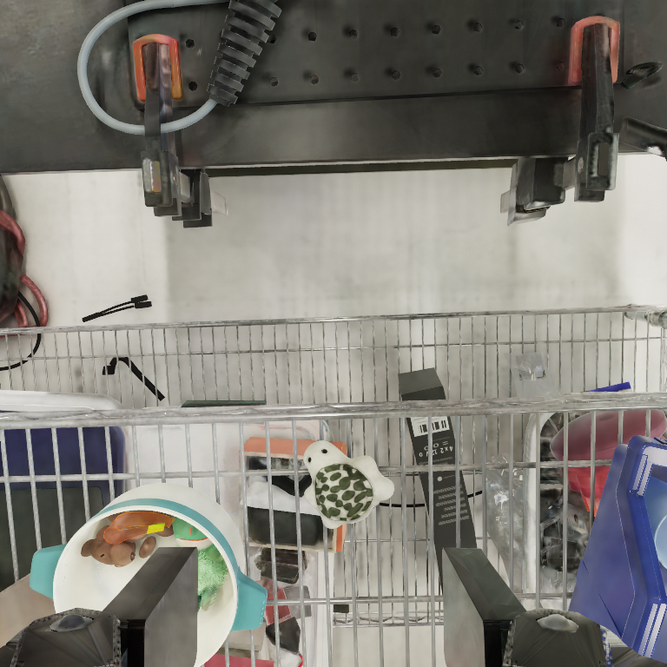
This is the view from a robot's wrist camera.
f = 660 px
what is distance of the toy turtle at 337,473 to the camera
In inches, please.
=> I'd estimate 18.5 in.
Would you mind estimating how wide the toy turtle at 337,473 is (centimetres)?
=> About 5.7 cm, judging by the image.
